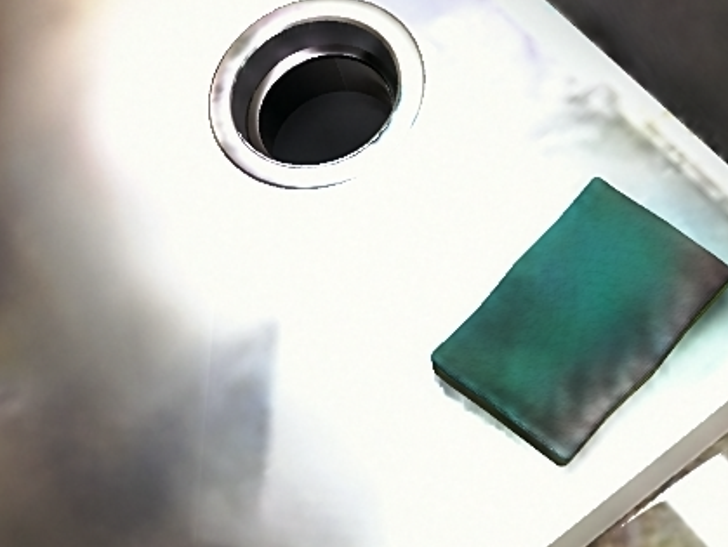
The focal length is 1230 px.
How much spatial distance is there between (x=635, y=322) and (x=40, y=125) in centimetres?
32.5

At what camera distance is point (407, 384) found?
54.6 centimetres

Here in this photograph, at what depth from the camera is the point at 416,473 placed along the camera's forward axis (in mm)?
529

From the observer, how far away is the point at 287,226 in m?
0.590

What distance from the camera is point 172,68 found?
25.24 inches

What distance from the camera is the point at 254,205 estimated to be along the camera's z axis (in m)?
0.598

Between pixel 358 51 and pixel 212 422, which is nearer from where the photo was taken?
pixel 212 422

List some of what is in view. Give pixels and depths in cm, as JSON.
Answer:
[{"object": "sponge", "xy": [628, 259], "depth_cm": 53.0}]

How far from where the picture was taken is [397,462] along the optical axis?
1.746ft

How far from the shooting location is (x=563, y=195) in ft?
1.865

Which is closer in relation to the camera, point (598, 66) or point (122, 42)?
point (598, 66)

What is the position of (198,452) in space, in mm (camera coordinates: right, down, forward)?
(-75, 81, 552)

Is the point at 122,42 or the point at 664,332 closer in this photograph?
the point at 664,332

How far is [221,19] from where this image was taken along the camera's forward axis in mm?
648

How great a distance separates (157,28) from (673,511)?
1.327 feet

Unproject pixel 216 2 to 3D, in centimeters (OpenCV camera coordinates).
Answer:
(-7.8, -14.4, 65.3)

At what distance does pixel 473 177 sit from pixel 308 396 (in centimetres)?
13.0

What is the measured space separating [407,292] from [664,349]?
119mm
